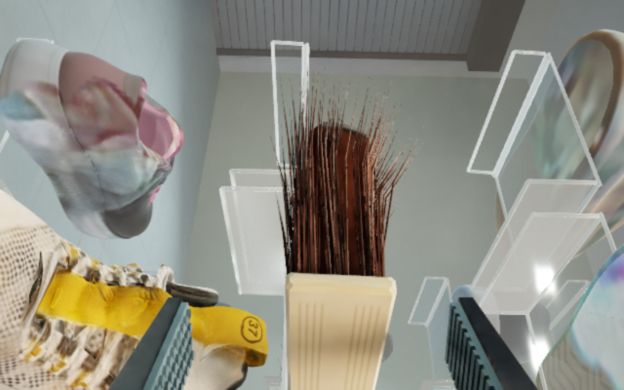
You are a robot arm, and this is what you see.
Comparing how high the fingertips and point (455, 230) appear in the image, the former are lower.
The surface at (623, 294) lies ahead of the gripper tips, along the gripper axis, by 78 mm.
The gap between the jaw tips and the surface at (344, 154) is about 55 mm.
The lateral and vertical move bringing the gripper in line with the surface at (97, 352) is 107 mm left and 58 mm down.
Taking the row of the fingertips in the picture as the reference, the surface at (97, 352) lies below it.
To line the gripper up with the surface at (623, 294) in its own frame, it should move 156 mm right and 38 mm down.
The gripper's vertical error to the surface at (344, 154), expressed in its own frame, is 52 mm up.
